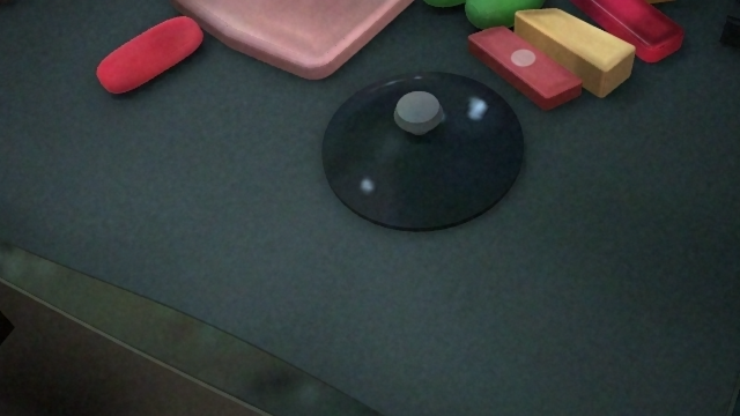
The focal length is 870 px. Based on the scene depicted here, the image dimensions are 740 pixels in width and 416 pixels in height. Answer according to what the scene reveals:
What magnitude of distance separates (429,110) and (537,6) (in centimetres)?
12.8

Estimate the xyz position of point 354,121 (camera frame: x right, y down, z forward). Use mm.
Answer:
(-9, -51, 517)

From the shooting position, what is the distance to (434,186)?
19.01 inches

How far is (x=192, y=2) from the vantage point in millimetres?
596

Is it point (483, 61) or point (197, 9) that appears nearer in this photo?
point (483, 61)

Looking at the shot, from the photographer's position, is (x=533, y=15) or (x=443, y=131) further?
(x=533, y=15)

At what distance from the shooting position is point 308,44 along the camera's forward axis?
566mm

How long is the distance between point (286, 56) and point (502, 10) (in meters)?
0.141

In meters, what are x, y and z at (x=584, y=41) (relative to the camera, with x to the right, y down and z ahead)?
(0.130, -0.101, 0.524)

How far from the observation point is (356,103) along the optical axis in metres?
0.530

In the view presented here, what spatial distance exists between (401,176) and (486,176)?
0.048 m

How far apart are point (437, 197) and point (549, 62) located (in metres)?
0.121

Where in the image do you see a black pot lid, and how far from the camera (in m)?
[385, 173], 0.490 m

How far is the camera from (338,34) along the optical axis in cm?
56.9

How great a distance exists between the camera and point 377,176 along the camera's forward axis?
1.610 ft

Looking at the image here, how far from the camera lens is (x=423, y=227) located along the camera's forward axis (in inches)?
18.88

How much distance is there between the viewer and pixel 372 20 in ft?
1.865

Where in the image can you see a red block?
(497,42)

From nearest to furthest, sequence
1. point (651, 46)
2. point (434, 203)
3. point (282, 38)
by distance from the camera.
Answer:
1. point (434, 203)
2. point (651, 46)
3. point (282, 38)
